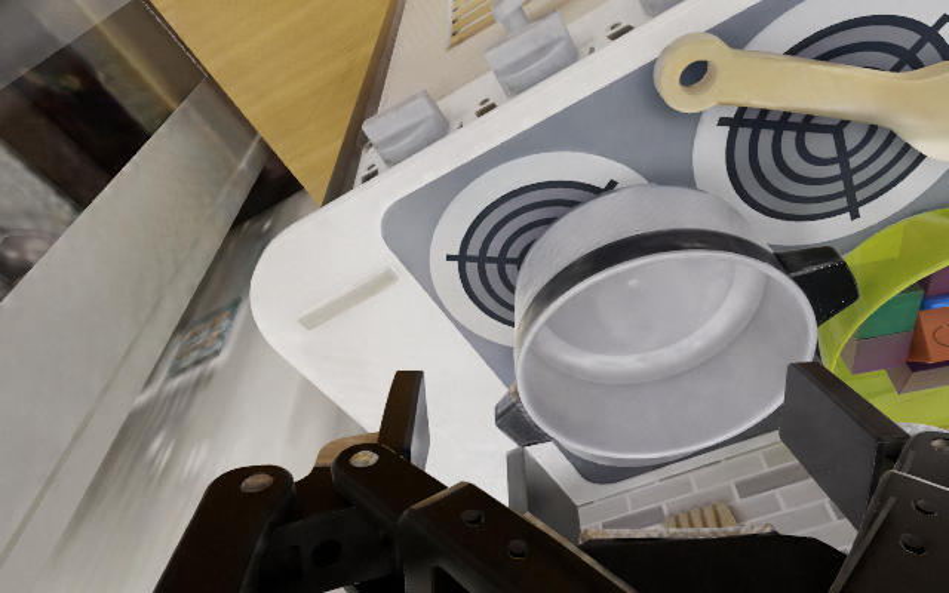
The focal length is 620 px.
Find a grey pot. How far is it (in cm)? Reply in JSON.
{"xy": [650, 344], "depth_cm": 33.4}
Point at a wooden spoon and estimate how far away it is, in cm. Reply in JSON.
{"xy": [918, 91], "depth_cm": 23.6}
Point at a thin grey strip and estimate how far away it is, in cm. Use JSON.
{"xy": [329, 306], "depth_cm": 31.1}
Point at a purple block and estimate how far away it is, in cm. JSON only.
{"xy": [854, 355], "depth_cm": 30.4}
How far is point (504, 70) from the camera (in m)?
0.295
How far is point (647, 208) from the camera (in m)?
0.250
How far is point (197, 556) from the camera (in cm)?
8.6
